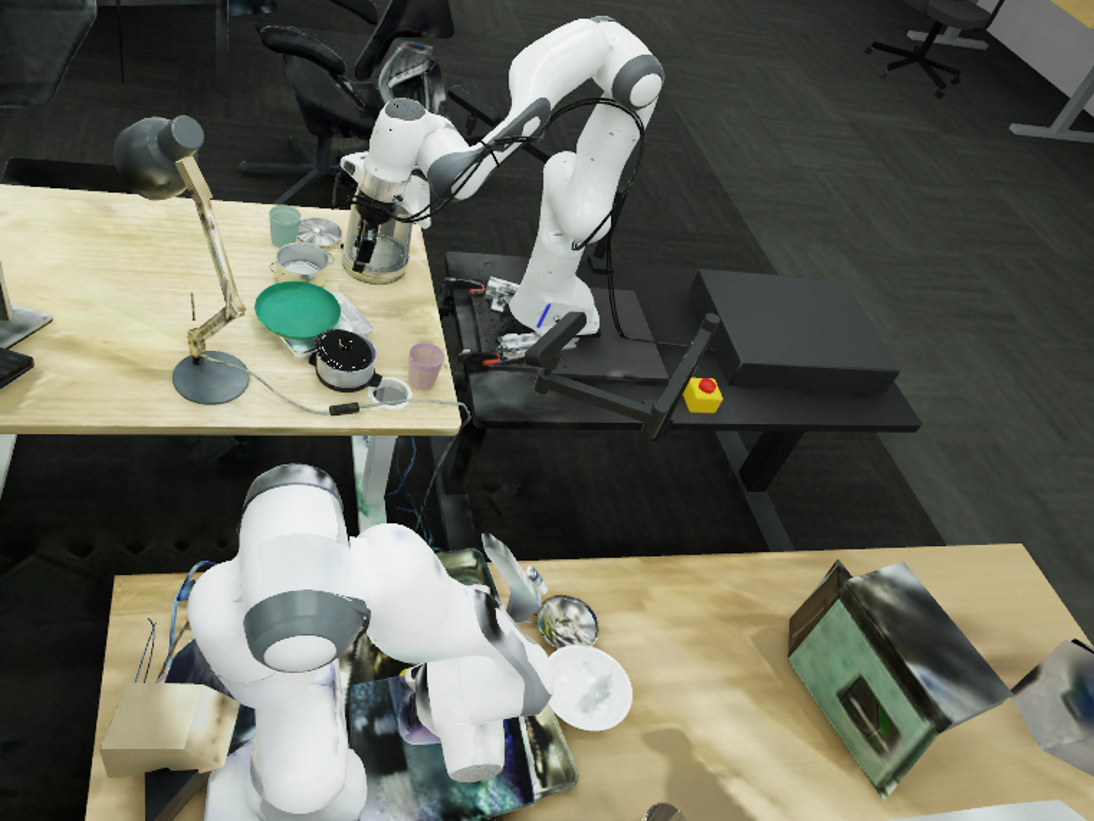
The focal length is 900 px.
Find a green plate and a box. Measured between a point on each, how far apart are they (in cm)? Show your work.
Green plate: at (308, 304), depth ≈ 200.5 cm
Box: at (916, 652), depth ≈ 149.4 cm
Difference across the image ≈ 126.2 cm
Depth difference = 200.5 - 149.4 = 51.1 cm
Total distance = √(difference across the image² + depth difference²) = √(126.2² + 51.1²) = 136.2 cm
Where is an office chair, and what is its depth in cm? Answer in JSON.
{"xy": [351, 107], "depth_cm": 326.2}
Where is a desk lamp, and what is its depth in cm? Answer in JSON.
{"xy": [154, 167], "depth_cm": 156.8}
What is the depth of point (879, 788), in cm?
155.5
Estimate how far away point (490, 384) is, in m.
2.088
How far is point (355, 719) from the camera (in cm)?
140.3
